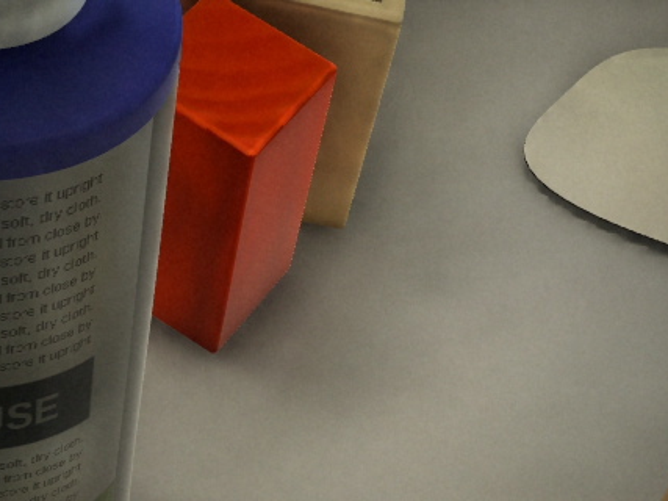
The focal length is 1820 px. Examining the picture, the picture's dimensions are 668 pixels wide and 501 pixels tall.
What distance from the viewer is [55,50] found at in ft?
0.685

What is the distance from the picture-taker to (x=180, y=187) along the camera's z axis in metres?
0.331

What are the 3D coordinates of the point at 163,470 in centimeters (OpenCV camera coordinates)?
(-3.2, 4.1, 34.2)

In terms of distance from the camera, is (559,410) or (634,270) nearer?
(559,410)

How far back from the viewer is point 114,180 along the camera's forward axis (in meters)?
0.217

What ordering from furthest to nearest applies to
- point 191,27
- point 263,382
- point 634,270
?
point 634,270
point 263,382
point 191,27

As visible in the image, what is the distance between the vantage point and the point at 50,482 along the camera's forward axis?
259 millimetres

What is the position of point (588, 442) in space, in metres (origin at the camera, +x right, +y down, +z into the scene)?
(0.051, 0.038, 0.363)

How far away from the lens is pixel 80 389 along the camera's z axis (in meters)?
0.246

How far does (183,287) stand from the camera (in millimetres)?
350

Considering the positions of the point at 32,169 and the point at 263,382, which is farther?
the point at 263,382

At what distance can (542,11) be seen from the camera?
43.9 centimetres

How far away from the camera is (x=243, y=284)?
0.350 metres

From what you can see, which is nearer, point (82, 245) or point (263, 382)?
point (82, 245)

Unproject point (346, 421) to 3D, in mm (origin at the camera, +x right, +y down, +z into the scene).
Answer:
(2, 33, 356)

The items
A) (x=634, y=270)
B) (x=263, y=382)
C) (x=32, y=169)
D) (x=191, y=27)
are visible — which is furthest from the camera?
(x=634, y=270)

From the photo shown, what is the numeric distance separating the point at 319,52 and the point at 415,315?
62 mm

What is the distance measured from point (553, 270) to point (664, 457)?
49 millimetres

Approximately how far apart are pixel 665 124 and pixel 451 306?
7.6cm

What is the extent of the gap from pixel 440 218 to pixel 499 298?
0.023m

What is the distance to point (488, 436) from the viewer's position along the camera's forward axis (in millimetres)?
360

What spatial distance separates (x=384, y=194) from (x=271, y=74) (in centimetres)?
7.4

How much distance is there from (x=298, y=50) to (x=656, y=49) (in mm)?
126
